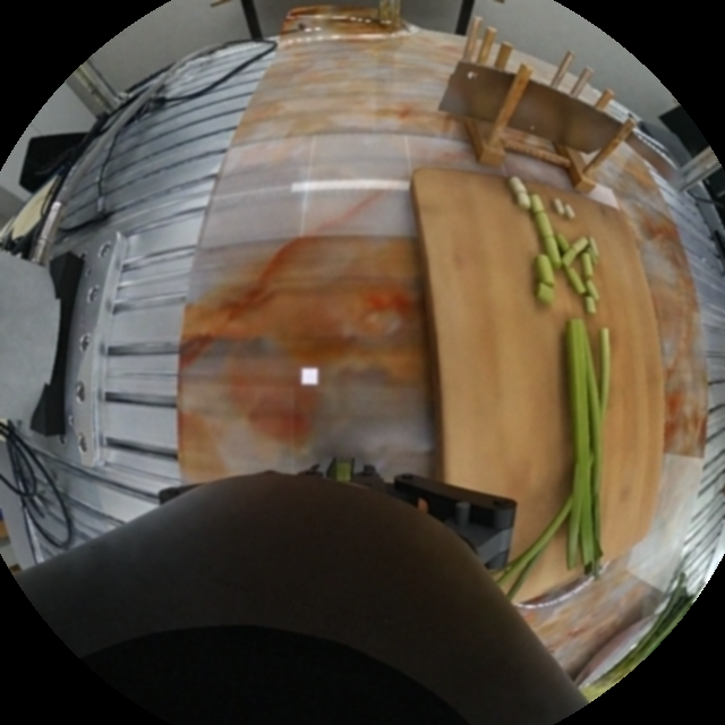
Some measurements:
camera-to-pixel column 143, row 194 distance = 196 mm
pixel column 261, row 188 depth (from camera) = 191 mm
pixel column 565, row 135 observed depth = 160 mm
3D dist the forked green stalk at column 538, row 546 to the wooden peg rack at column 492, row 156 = 295 mm
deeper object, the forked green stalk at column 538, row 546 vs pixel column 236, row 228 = Pixel column 236, row 228
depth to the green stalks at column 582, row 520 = 122 mm
